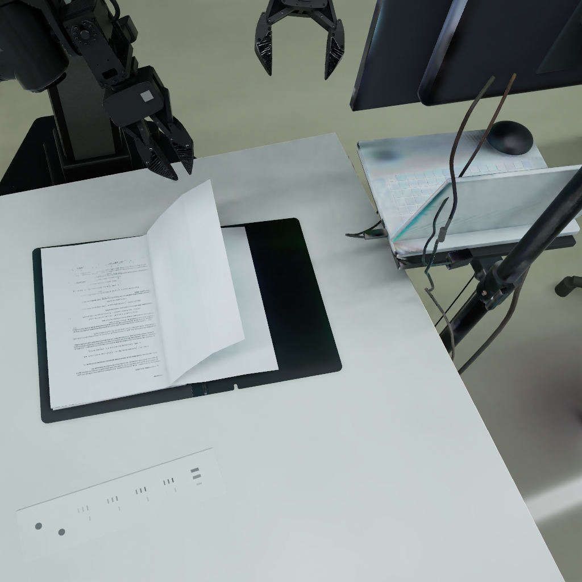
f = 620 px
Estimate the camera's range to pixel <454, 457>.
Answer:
103.0 cm
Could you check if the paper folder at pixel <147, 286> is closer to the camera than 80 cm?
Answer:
nope
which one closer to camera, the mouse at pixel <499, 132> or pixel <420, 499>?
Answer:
pixel <420, 499>
